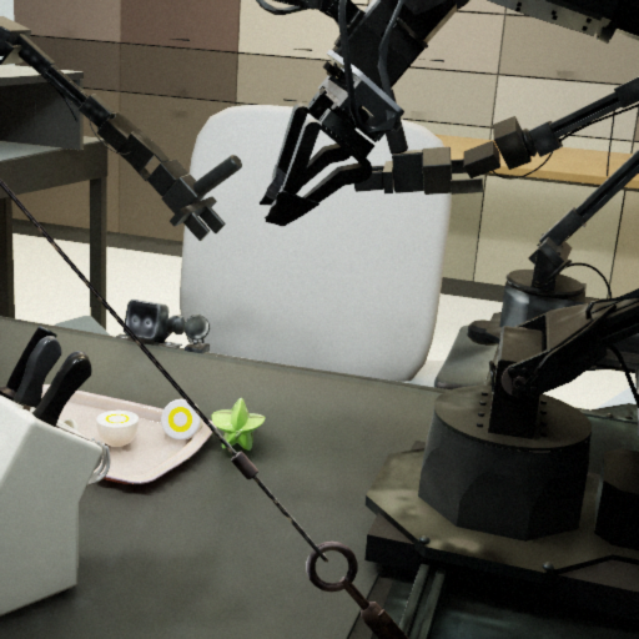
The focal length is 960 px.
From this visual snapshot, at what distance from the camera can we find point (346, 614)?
676 millimetres

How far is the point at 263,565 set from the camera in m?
0.731

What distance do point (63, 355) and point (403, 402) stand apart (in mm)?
404

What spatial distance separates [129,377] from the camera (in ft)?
3.542

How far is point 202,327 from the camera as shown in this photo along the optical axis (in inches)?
46.59

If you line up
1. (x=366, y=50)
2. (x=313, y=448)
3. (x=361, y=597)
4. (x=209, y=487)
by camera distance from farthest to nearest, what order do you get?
(x=313, y=448) → (x=209, y=487) → (x=366, y=50) → (x=361, y=597)

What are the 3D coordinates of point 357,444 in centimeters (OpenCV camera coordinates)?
(3.8, 12.4, 95.0)

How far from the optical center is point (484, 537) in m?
0.718

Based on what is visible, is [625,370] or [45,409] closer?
[45,409]

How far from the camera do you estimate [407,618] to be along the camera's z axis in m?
0.647

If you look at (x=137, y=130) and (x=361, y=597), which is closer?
(x=361, y=597)

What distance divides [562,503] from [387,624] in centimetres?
40.6

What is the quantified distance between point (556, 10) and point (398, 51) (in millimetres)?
108

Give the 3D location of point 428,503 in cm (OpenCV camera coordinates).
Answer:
(8.6, 14.5, 76.1)

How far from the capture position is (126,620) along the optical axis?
0.654 metres

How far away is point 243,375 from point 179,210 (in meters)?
0.377

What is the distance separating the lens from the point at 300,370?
3.711 feet
